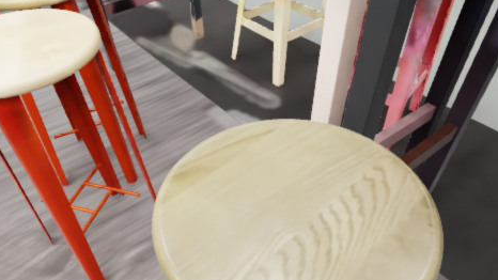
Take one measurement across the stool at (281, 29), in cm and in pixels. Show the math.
Physical size ≈ 35.9 cm
Edges: (236, 24), (306, 33)
Size in pixels = √((306 - 236)² + (33 - 24)²) = 71 px
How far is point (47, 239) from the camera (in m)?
1.260
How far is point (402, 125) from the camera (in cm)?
109.3
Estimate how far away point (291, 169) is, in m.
0.484
